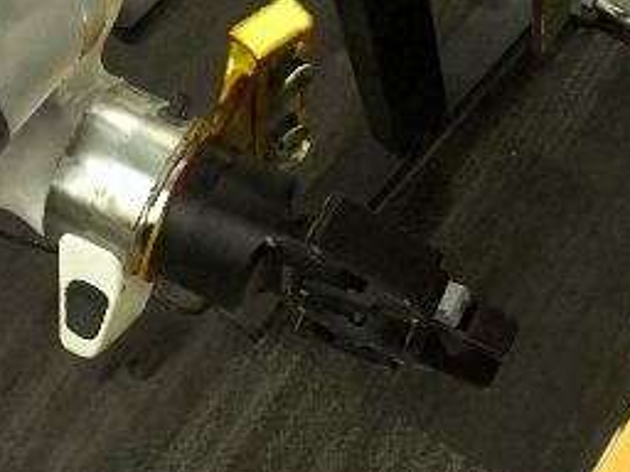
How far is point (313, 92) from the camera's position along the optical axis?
70.87 inches

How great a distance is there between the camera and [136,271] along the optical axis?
2.398 feet

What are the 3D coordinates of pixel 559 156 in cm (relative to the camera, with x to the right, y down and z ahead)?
(28.6, -9.4, 171.7)

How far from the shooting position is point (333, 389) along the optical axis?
164.9 cm

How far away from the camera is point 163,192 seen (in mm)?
694

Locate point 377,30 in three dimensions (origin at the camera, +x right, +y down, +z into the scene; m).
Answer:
(0.061, -0.201, 1.435)

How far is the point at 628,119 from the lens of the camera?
1.722 meters

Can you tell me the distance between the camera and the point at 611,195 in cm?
168.8

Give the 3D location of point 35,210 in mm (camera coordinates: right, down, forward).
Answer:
(-134, -12, 703)

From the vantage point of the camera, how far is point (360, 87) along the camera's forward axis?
1.585m

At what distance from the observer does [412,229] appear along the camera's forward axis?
1709 millimetres

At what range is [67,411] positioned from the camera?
5.536ft

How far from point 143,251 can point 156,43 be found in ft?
3.888
